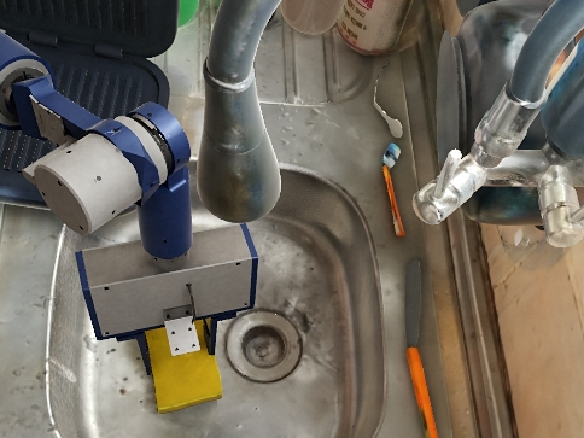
the spot at pixel (64, 350) camera depth	689 mm.
closer: the spot at pixel (428, 368) or the spot at pixel (328, 173)	The spot at pixel (428, 368).
est. distance the spot at pixel (233, 93) to the spot at pixel (328, 173)	487 mm.
foreground pick, the spot at pixel (0, 24) vs the spot at pixel (233, 93)	The spot at pixel (233, 93).
